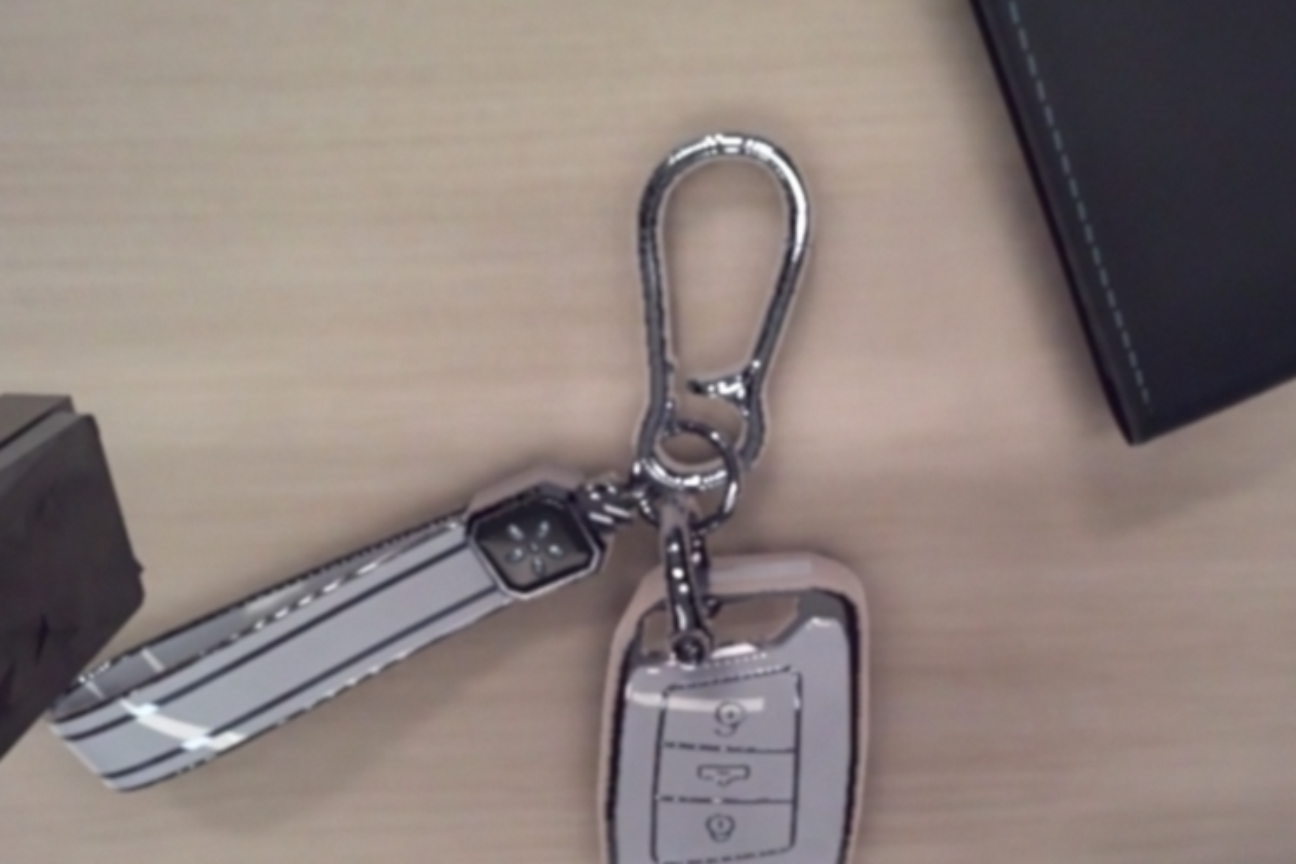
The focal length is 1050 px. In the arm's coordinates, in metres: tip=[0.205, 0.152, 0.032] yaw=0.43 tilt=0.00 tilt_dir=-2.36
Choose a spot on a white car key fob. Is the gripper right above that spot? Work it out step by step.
White car key fob: at (730, 799)
Spot straight below the gripper: (734, 271)
Gap right in the picture ≈ 0.002 m
Gap up in the picture ≈ -0.076 m
Picture right, in the arm's axes = (cos(yaw), sin(yaw)) = (cos(0.43), sin(0.43)) = (0.909, 0.417)
Picture up, in the arm's axes = (-sin(yaw), cos(yaw)) = (-0.417, 0.909)
Move = gap right × picture right + gap up × picture up = 0.002 × (0.909, 0.417) + (-0.076) × (-0.417, 0.909) = (0.034, -0.068) m
New position = tip + move = (0.205, 0.152) + (0.034, -0.068) = (0.239, 0.084) m
Distance to move = √(0.034² + (-0.068)²) = 0.076 m
Lined up (within 0.02 m)? 0.076 ≥ 0.02, so no
